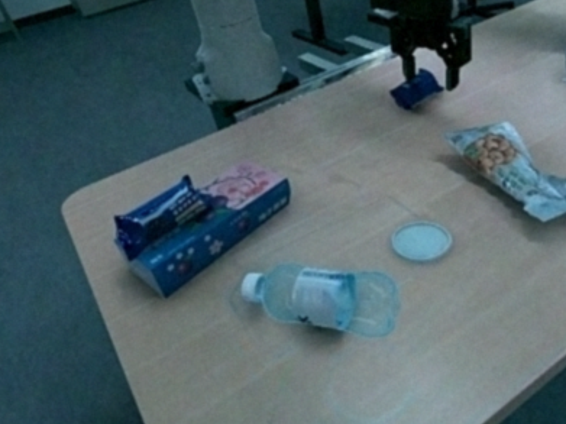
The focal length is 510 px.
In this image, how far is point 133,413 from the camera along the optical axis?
137.4 centimetres

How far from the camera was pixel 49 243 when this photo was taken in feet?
6.882

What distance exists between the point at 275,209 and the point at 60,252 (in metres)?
1.559

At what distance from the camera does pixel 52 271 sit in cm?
195.0

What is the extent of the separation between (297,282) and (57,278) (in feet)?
5.288

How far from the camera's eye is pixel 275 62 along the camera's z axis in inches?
40.65

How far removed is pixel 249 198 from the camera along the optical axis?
665 mm

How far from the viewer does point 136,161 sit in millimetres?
2496

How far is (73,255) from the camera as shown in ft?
6.566

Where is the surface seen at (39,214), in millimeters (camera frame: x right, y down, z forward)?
(-983, 13, 2290)

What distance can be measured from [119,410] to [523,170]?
120.6 centimetres

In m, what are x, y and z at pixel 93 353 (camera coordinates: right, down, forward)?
(-0.536, 0.413, 1.578)

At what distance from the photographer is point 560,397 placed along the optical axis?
1.093 metres

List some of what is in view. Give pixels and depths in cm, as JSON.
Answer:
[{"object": "silver snack bag", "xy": [490, 158], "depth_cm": 64.1}, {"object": "blue pack", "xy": [421, 80], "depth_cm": 86.0}, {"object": "white round disc", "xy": [404, 238], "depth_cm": 61.0}]
